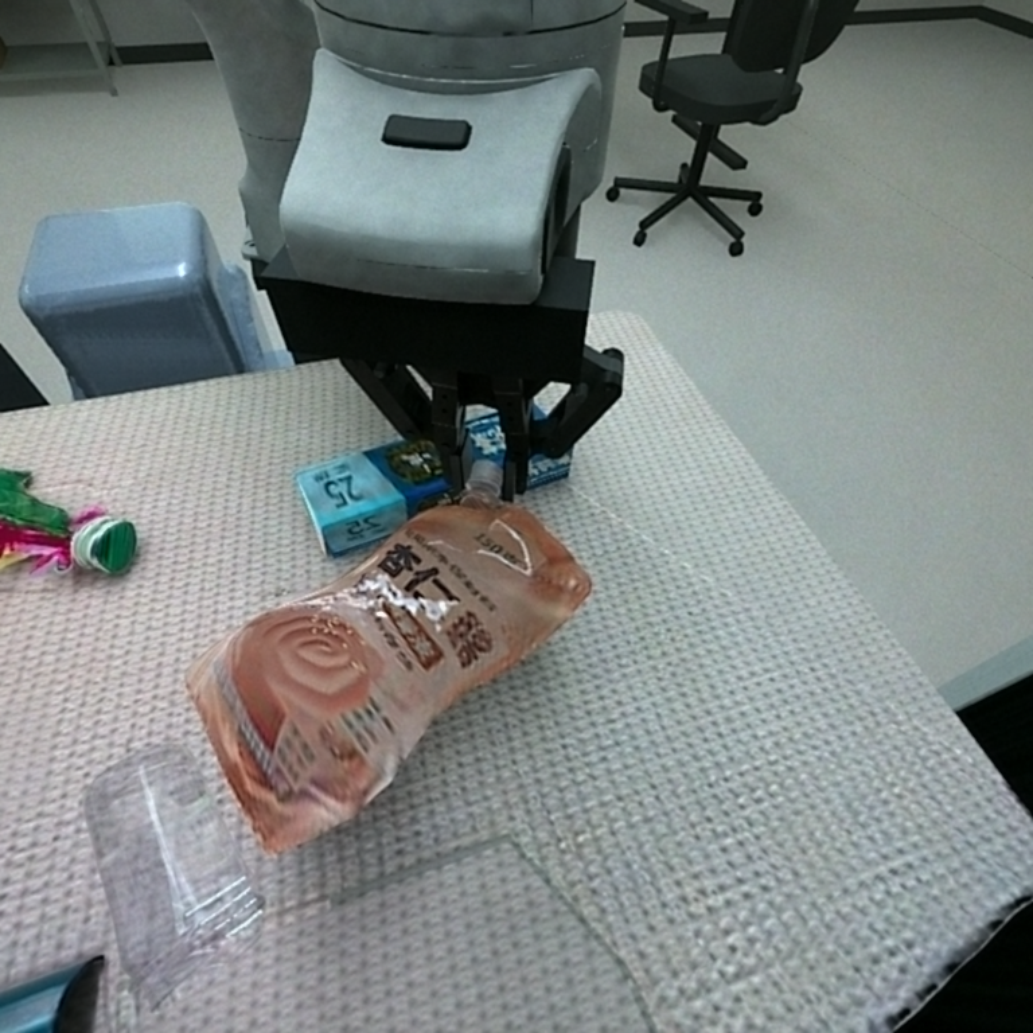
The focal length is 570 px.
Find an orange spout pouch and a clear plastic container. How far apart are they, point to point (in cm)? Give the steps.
Orange spout pouch: pixel (459, 577), depth: about 28.4 cm
Clear plastic container: pixel (197, 873), depth: about 28.6 cm
Offset in the image plane: about 19.8 cm
Depth offset = 28.6 - 28.4 = 0.2 cm
Distance = sqrt(offset in the image plane^2 + depth offset^2) = sqrt(19.8^2 + 0.2^2) = 19.8 cm
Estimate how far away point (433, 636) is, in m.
0.271
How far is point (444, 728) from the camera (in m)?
0.385
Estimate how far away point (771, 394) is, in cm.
170.5
